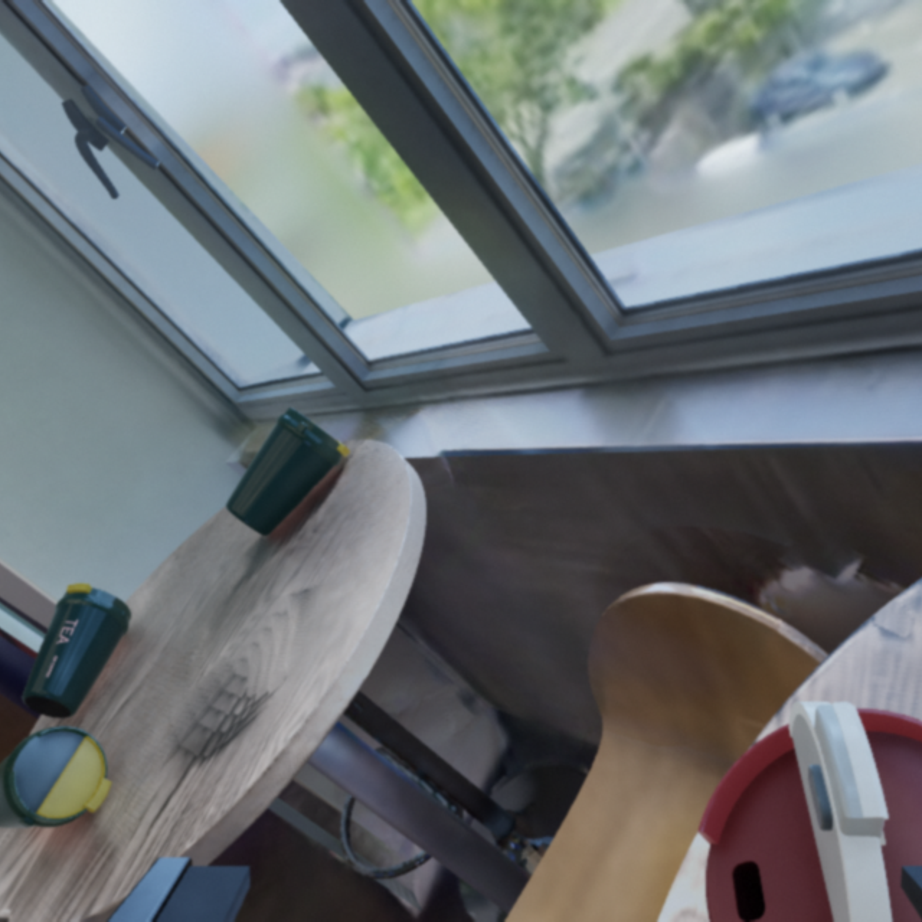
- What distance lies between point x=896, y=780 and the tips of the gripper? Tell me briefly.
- Around 14.7 cm to point x=896, y=780.
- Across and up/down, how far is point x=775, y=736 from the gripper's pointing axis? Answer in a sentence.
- You'd move 7.5 cm right and 3.2 cm down.
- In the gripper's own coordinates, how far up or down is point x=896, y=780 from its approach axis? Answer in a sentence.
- Move 3.4 cm down.
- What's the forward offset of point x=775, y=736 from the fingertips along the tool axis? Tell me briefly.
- Around 12.7 cm to go.
